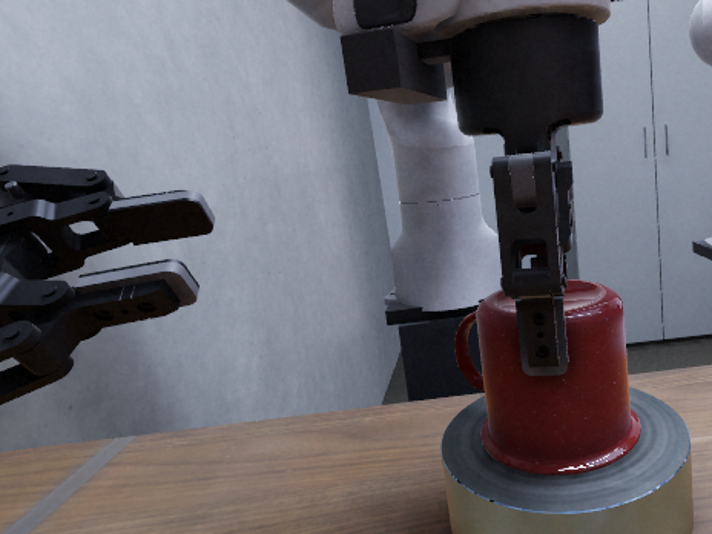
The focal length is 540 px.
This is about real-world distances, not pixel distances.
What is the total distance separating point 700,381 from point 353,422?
0.964 ft

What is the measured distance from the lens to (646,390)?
402mm

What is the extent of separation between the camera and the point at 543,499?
241 mm

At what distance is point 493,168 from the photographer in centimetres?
20.8

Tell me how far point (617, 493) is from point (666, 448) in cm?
4.6

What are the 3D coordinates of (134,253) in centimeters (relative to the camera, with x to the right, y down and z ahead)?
(-31.6, -2.4, 95.6)

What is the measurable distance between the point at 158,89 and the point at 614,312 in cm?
100.2

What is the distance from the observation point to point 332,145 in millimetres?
2156

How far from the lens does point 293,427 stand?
1.588 ft

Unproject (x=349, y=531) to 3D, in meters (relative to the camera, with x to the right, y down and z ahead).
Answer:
(0.003, 0.155, 0.334)

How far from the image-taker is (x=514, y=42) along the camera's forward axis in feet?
0.725

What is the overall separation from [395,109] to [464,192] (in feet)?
0.465

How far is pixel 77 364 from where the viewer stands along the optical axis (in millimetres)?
823

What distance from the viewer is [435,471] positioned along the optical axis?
1.213 ft

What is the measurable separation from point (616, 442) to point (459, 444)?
0.088m

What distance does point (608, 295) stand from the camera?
258 mm

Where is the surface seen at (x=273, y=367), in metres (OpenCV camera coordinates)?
(-0.163, 0.239, 1.404)
